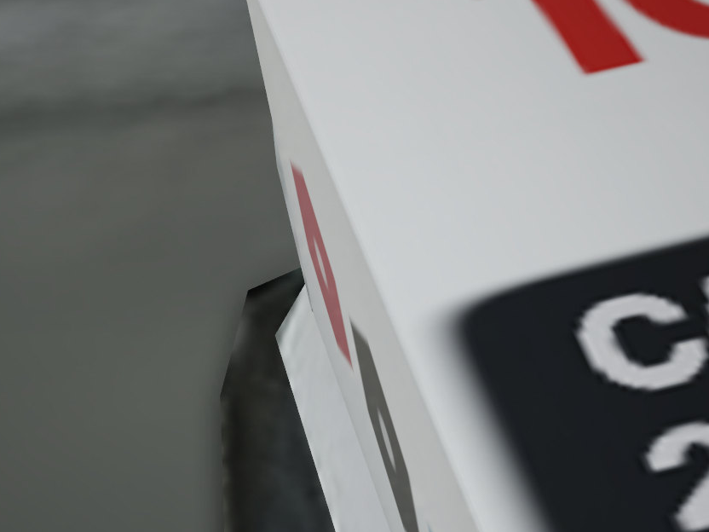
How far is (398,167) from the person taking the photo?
0.15 m

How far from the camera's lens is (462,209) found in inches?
5.59

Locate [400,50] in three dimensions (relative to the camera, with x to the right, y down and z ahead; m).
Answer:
(0.004, -0.020, 0.165)

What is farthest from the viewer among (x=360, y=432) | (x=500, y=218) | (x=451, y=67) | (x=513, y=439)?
(x=360, y=432)

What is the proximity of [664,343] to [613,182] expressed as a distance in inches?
0.84

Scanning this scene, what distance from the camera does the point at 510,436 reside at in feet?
0.39

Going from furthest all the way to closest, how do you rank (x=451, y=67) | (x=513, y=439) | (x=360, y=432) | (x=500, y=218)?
1. (x=360, y=432)
2. (x=451, y=67)
3. (x=500, y=218)
4. (x=513, y=439)

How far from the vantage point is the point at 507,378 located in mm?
124

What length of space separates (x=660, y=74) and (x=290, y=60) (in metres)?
0.04

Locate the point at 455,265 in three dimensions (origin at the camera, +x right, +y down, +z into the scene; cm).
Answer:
(0.8, 0.0, 13.6)

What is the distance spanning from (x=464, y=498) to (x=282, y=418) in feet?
0.47

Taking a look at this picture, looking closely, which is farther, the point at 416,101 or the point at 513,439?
the point at 416,101

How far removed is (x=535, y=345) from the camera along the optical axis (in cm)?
12.7

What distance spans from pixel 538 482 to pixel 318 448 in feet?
0.42

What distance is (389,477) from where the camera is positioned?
17.4 cm

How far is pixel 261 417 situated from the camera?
0.26m

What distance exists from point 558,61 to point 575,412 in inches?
1.90

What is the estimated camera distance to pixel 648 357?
124 millimetres

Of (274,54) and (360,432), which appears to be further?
(360,432)

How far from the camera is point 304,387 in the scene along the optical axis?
9.94 inches

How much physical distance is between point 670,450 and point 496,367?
1.5cm

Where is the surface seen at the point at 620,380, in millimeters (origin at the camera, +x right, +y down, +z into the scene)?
(19, 8, 122)

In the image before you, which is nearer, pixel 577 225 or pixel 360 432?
pixel 577 225
